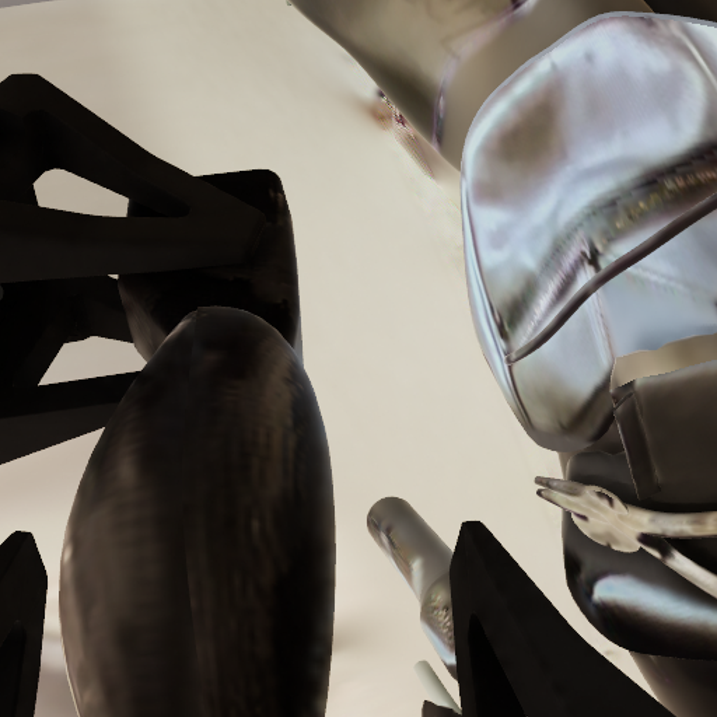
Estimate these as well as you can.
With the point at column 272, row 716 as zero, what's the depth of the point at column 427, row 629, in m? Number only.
0.285

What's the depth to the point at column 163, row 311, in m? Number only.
0.140

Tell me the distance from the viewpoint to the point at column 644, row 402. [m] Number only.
0.329

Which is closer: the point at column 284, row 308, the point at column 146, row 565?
point at column 146, row 565

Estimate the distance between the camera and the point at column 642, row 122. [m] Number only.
0.380

